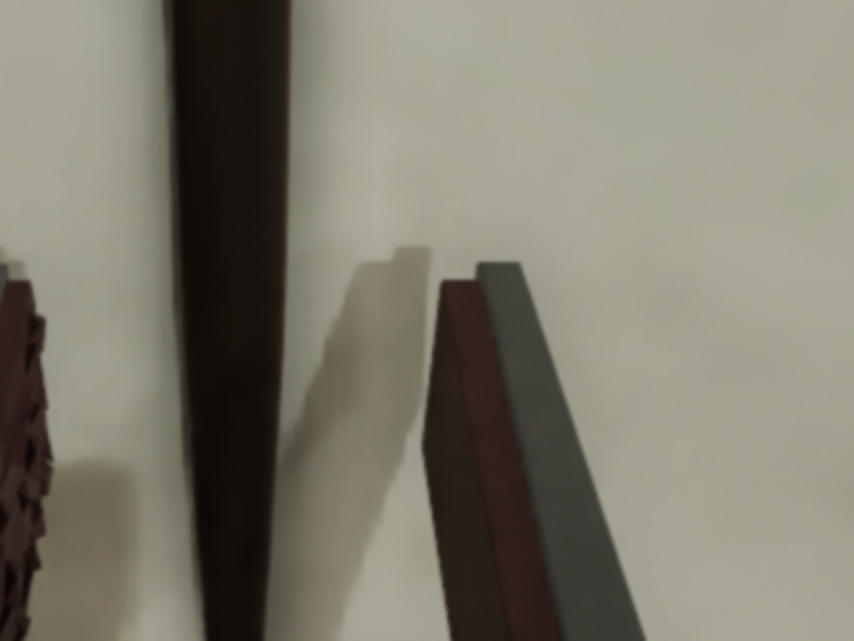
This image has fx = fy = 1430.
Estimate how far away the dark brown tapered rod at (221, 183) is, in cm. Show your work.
True size ≈ 1.0 cm
Edges: (176, 183), (289, 183)
Size in the image = 289 − 176 = 113 px
Distance from the camera = focal length × true size / size in the image = 1430 × 1.0 / 113 = 12.7 cm
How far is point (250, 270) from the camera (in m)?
0.132
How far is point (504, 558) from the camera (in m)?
0.091
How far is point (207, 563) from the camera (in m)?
0.153
